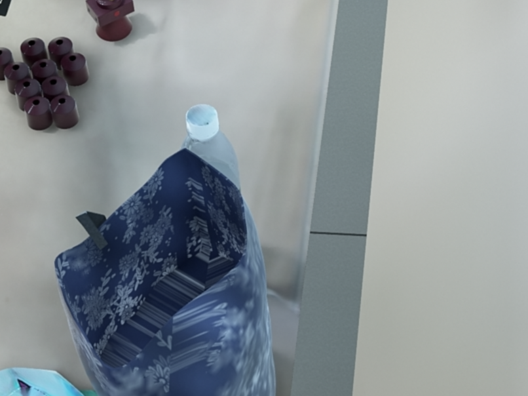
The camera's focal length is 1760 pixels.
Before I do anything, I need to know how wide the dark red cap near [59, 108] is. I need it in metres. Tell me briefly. 0.03 metres wide.
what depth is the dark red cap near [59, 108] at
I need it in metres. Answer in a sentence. It's about 1.99 metres away.
